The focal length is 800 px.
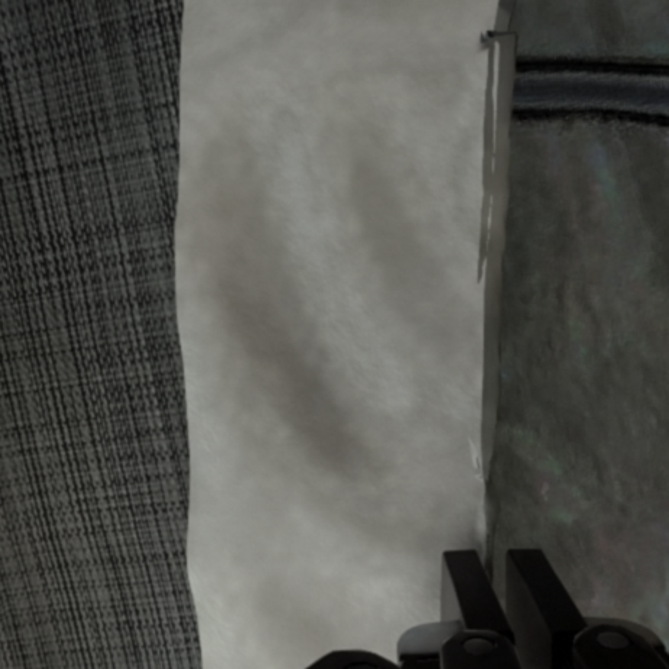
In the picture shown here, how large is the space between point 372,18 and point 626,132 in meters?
0.110

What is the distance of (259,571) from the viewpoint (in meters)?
0.183

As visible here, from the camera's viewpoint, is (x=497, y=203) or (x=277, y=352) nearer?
(x=497, y=203)

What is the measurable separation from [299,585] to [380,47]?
0.383 ft

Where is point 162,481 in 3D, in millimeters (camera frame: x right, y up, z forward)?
(-61, -53, 286)

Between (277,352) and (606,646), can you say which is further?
(277,352)

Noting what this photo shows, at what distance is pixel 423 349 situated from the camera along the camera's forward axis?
0.548ft

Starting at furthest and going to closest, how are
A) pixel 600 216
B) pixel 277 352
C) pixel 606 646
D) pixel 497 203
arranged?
pixel 600 216
pixel 277 352
pixel 497 203
pixel 606 646

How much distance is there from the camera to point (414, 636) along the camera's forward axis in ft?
0.432

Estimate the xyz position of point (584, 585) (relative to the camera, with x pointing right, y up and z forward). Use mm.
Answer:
(79, -79, 246)

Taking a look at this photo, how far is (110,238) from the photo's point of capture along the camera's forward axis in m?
0.278

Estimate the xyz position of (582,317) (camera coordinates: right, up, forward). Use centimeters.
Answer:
(7.6, 0.5, 24.4)

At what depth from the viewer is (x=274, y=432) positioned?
7.04 inches

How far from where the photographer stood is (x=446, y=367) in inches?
6.51

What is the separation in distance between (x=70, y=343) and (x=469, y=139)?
0.596 ft

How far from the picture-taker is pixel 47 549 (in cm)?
29.9

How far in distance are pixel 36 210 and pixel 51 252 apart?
1.5cm

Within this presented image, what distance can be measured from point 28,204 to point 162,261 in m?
0.051

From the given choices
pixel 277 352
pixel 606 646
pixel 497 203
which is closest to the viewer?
pixel 606 646

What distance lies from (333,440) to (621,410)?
11.3 cm

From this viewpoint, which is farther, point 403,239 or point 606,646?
point 403,239

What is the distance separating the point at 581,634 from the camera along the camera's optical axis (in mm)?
120

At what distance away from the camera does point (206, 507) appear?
7.38 inches
